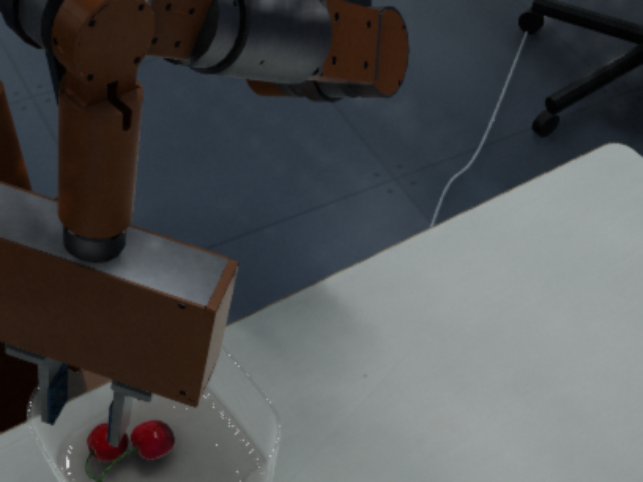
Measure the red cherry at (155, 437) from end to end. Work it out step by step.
True span ≈ 3.0 cm
Opposite edges: (136, 447), (171, 429)
Span in the image = √((171 - 136)² + (447 - 429)²) = 39 px
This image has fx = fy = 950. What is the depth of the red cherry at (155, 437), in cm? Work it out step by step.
Depth = focal length · true span / span in the image = 950 · 3.0 / 39 = 73.1 cm
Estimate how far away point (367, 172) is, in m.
2.02
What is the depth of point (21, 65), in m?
2.23
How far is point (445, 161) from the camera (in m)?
2.04
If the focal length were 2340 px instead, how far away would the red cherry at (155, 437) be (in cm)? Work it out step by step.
Depth = focal length · true span / span in the image = 2340 · 3.0 / 39 = 180.0 cm
